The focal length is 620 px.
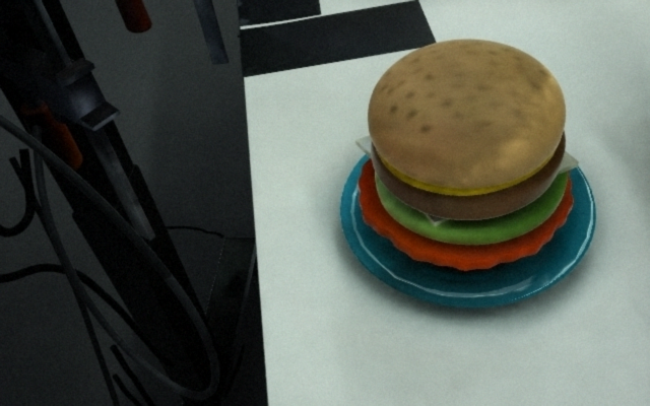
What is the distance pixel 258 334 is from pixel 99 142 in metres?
0.768

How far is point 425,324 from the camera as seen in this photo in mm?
219

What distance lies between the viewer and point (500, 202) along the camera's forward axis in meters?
0.195

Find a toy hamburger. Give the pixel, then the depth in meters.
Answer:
(475,164), 0.186 meters

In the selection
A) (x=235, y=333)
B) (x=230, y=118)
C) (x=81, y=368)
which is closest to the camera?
(x=235, y=333)

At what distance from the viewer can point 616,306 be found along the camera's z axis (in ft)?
0.704

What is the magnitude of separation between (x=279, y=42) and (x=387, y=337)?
0.203 m

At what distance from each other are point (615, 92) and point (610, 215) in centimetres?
7.9

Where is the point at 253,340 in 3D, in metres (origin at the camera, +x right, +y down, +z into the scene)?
(-0.131, 0.252, 1.132)

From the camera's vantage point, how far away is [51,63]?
0.389 meters

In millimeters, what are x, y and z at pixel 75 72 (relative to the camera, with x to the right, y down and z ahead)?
(-151, -79, 375)

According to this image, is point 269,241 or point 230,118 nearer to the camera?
point 269,241

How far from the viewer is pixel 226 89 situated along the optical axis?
167.8cm

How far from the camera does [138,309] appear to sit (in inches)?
30.31

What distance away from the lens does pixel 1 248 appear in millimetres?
1375

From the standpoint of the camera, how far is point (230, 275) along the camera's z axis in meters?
1.135

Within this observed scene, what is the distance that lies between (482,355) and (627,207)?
90 mm

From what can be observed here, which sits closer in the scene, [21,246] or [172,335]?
[172,335]
